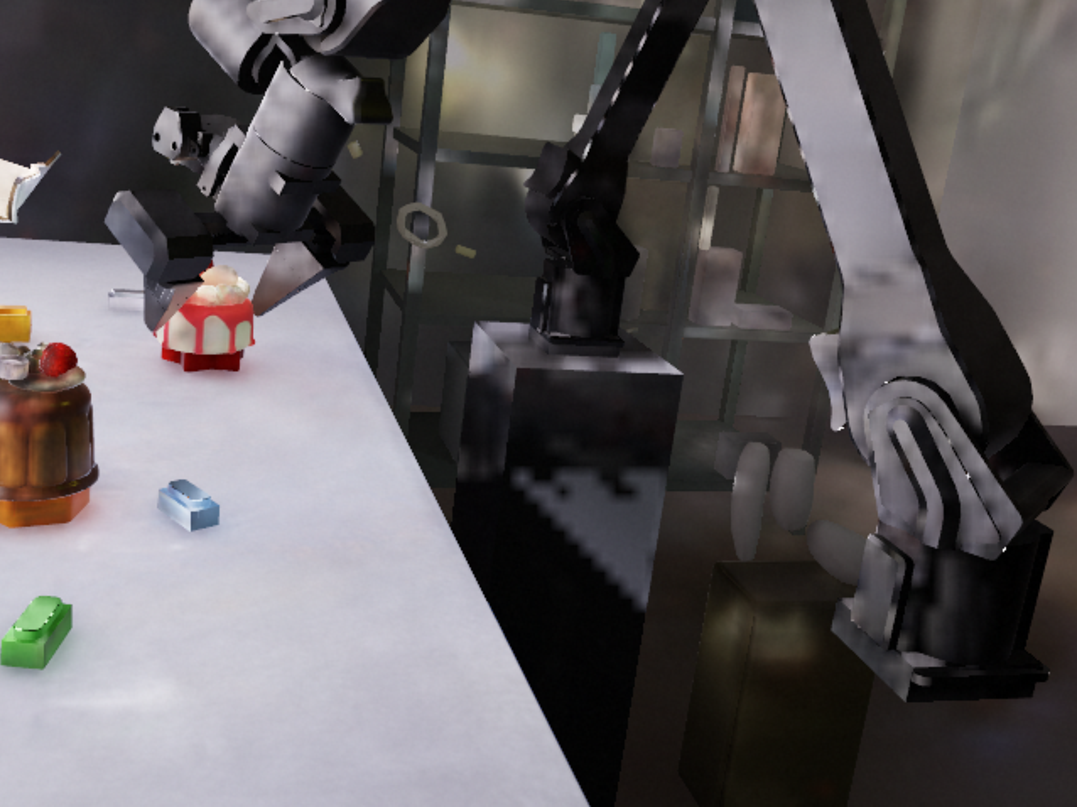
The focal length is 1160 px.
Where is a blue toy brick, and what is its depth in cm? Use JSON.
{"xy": [183, 495], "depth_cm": 55.8}
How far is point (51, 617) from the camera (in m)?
0.437
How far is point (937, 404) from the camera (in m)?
0.454
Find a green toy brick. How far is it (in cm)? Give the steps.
Position in the image: (24, 645)
Edge pixels: (14, 666), (60, 599)
Apparent size = sqrt((60 - 14)**2 + (666 - 599)**2) = 81 px
Real size ~ 3.0 cm
Depth = focal length * real size / apparent size = 1160 * 3.0 / 81 = 43.0 cm
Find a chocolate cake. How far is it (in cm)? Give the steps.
Position in the image: (22, 443)
Edge pixels: (27, 347), (27, 501)
Apparent size = 501 - 347 = 154 px
Real size ~ 7.0 cm
Depth = focal length * real size / apparent size = 1160 * 7.0 / 154 = 52.7 cm
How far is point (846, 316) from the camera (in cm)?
48.9
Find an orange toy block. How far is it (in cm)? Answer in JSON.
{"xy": [2, 328], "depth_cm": 80.7}
